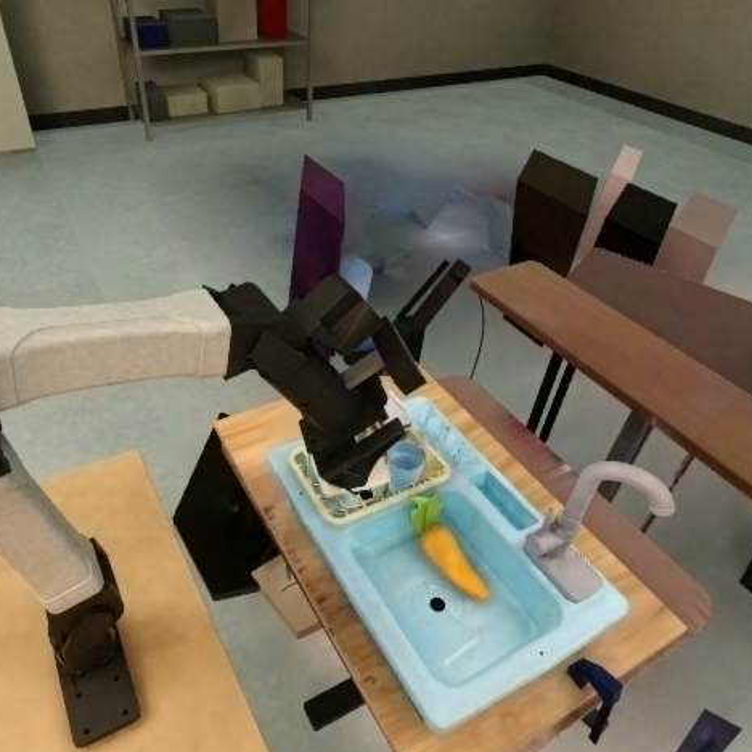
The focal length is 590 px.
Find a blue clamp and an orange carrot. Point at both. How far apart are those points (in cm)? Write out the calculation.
Blue clamp: at (580, 670), depth ~ 64.3 cm
Orange carrot: at (445, 559), depth ~ 70.7 cm
Gap across the image ~ 16.7 cm
Depth gap = 70.7 - 64.3 = 6.4 cm
Straight-line distance = sqrt(gap across the image**2 + depth gap**2) = sqrt(16.7**2 + 6.4**2) = 17.9 cm
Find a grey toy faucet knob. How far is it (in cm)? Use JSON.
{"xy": [545, 542], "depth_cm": 64.1}
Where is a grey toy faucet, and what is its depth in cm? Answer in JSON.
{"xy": [569, 568], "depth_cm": 66.2}
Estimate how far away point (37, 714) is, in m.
0.643
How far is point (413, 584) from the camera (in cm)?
71.5
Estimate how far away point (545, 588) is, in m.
0.662
